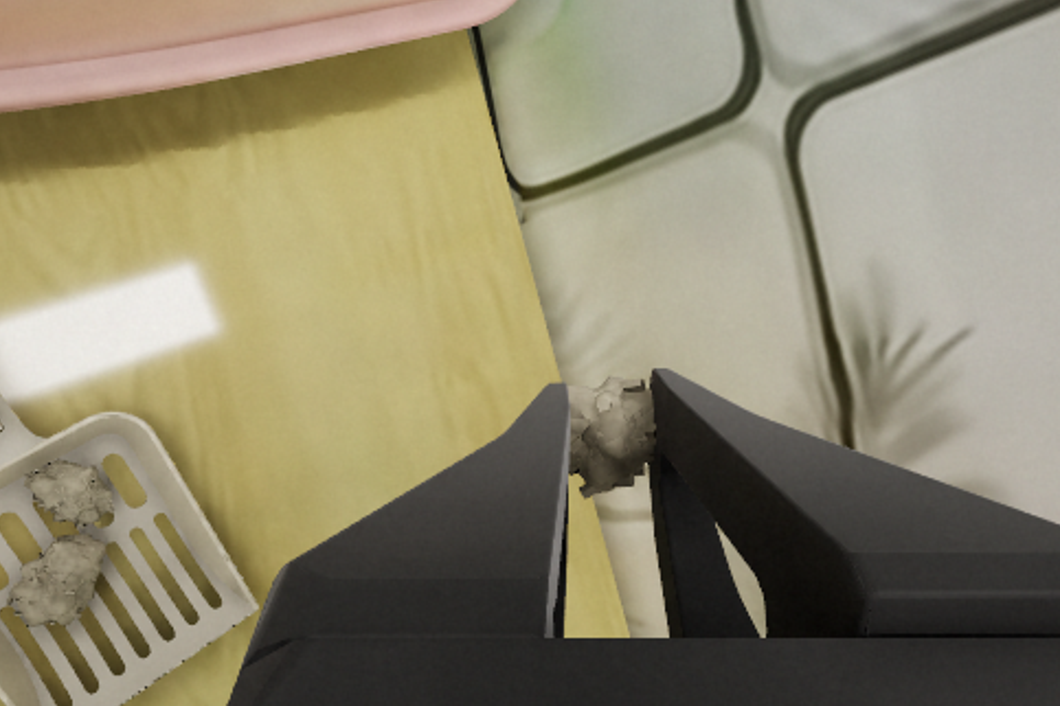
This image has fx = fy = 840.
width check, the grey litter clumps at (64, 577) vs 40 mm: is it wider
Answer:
nope
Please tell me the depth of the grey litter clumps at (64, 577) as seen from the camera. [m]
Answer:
0.348
